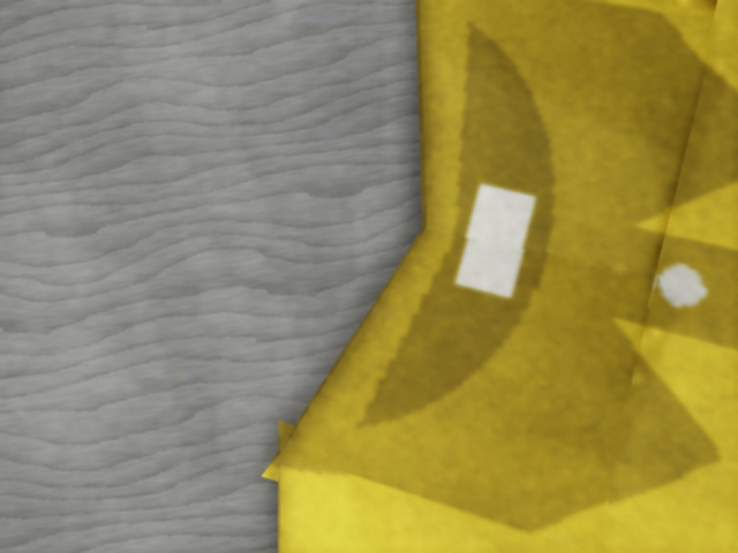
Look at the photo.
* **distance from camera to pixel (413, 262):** 17.8 centimetres
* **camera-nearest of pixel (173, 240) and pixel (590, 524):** Pixel (590, 524)
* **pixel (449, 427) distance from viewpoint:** 17.0 centimetres
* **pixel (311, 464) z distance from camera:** 17.4 centimetres
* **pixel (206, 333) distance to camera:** 18.4 centimetres
